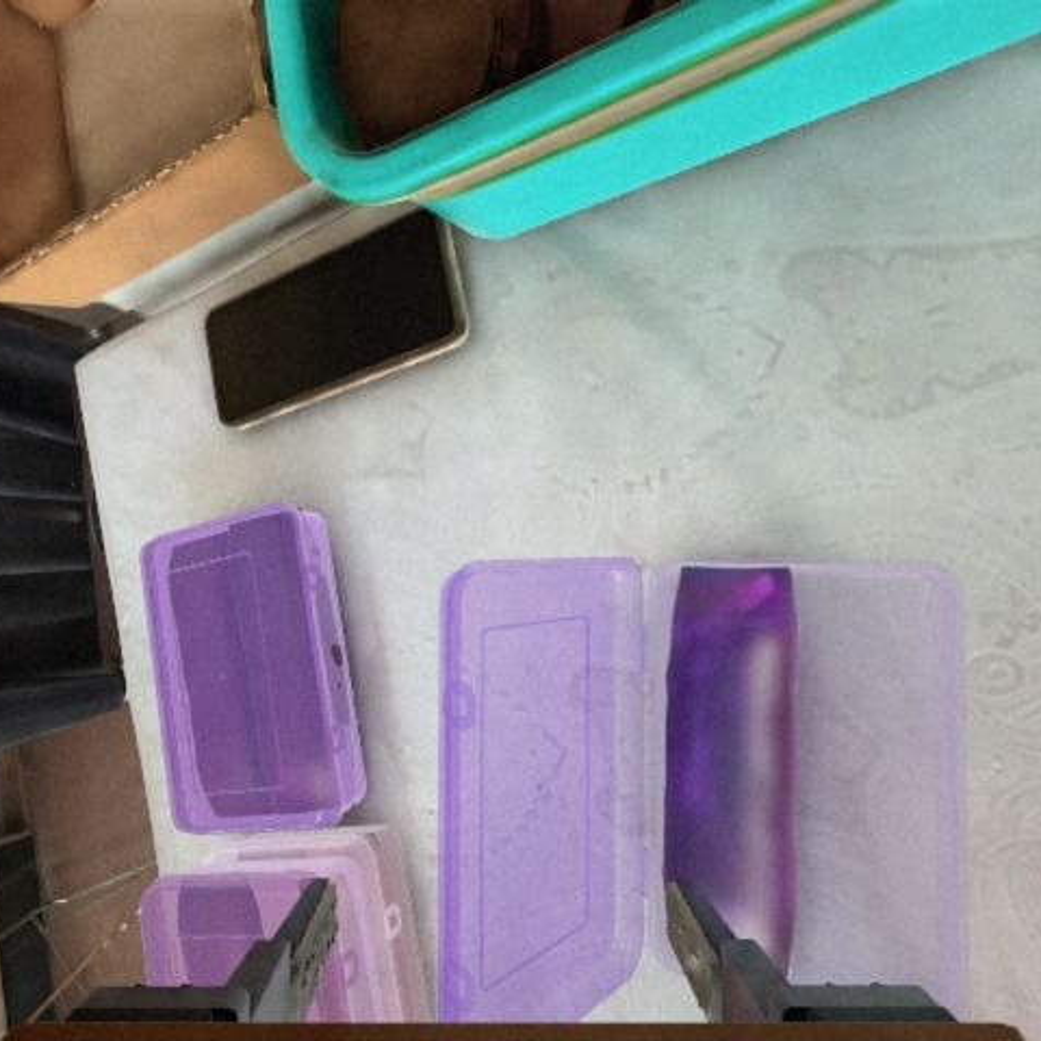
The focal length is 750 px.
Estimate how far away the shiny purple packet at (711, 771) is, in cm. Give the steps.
True span ≈ 4.7 cm
Edge pixels: (665, 771), (797, 772)
Apparent span = √((797 - 665)² + (772 - 771)²) = 132 px
Distance from the camera = focal length × true span / apparent span = 750 × 4.7 / 132 = 26.7 cm
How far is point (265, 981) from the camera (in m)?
0.142
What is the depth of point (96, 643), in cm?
128.1
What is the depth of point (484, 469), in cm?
35.0
